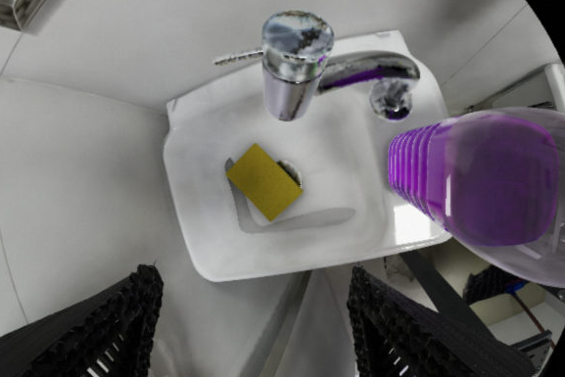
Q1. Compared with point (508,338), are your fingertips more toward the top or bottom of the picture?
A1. top

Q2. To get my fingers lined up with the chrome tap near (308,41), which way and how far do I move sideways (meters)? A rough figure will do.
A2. right 0.02 m

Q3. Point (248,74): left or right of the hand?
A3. left

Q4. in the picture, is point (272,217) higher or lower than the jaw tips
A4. higher

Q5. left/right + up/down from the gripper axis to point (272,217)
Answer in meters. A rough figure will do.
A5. right 0.02 m and down 0.13 m

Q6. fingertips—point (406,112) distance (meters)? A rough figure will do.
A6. approx. 0.27 m

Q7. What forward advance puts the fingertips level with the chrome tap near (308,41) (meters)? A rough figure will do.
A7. approx. 0.03 m

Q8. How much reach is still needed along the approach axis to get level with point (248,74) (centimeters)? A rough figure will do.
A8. approx. 28 cm

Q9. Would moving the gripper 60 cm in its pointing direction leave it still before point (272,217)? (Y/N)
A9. N

